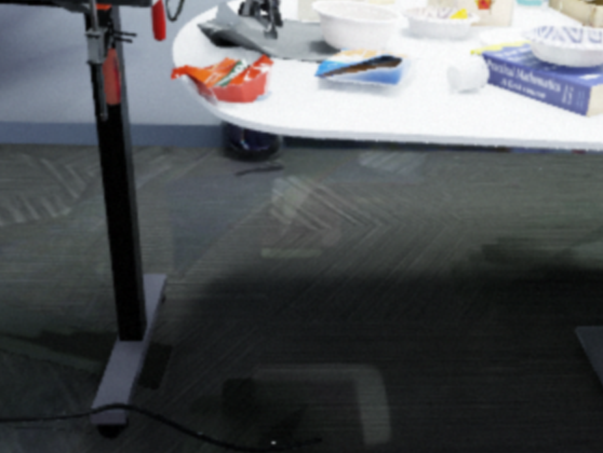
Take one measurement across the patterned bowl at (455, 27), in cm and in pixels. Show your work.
Physical span ≈ 11.8 cm
Edges: (408, 23), (470, 23)
Apparent span = 470 - 408 = 62 px
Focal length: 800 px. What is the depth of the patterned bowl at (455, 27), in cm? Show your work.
Depth = focal length × physical span / apparent span = 800 × 11.8 / 62 = 152.3 cm
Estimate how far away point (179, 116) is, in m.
3.04
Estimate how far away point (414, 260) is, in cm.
234.7
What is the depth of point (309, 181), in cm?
284.6
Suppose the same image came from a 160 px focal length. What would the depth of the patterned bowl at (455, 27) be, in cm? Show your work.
Depth = focal length × physical span / apparent span = 160 × 11.8 / 62 = 30.5 cm
